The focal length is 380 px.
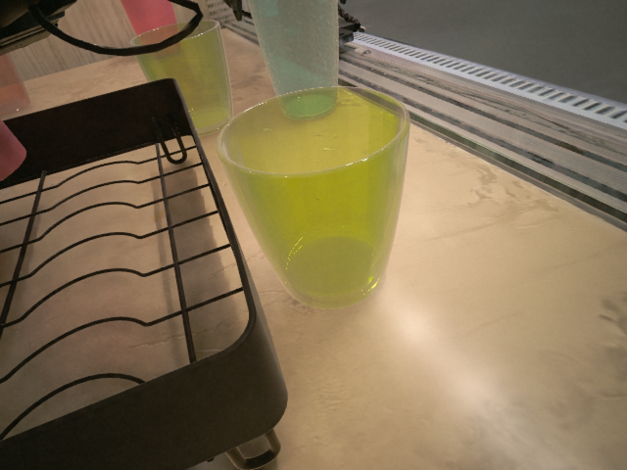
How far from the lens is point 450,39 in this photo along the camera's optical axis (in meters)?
0.52

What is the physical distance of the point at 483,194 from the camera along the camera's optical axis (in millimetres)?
258

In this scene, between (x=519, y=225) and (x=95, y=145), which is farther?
(x=95, y=145)

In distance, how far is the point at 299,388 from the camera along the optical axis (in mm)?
173

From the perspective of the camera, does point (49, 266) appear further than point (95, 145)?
No

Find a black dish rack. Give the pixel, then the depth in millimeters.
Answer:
(101, 434), 101 millimeters

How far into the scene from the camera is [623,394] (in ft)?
0.50

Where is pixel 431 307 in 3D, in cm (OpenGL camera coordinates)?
(6.0, -3.7, -19.5)

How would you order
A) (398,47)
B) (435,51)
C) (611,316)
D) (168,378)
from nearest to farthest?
(168,378) → (611,316) → (435,51) → (398,47)

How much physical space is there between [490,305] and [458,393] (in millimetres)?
51

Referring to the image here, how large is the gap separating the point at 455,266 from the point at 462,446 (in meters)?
0.10

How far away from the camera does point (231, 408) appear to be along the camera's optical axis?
11.6 cm

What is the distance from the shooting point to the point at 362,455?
0.487ft

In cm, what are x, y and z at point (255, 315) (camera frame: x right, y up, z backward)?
(-1.7, -2.3, -10.9)

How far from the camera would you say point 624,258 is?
202 mm

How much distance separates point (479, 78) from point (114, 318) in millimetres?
405

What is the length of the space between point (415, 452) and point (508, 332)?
0.07 m

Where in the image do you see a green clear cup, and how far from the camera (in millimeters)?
(352,167), 135 millimeters

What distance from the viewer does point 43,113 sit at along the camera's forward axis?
294 mm
